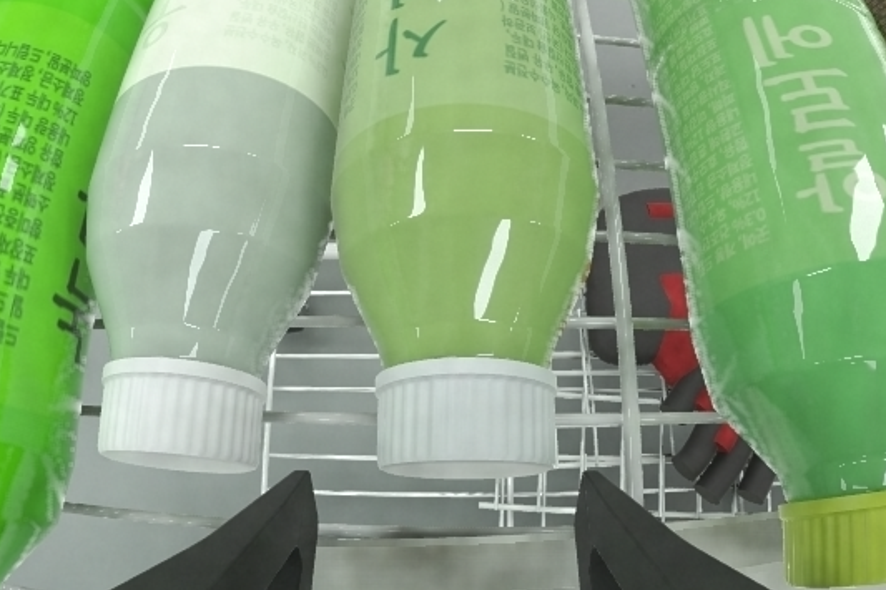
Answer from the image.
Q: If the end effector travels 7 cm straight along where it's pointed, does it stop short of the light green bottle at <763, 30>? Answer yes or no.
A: No
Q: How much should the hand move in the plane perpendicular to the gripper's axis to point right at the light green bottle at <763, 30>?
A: Right 6.2 cm, up 8.6 cm
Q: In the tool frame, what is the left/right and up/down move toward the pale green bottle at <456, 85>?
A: Right 0.2 cm, up 7.1 cm
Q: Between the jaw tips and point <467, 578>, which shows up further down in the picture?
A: Point <467, 578>
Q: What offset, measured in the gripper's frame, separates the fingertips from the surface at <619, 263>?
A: Right 4.1 cm, up 2.7 cm, forward 5.2 cm
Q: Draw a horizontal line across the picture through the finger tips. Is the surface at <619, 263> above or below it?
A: Above
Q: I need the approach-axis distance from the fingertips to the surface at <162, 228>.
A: 0.6 cm
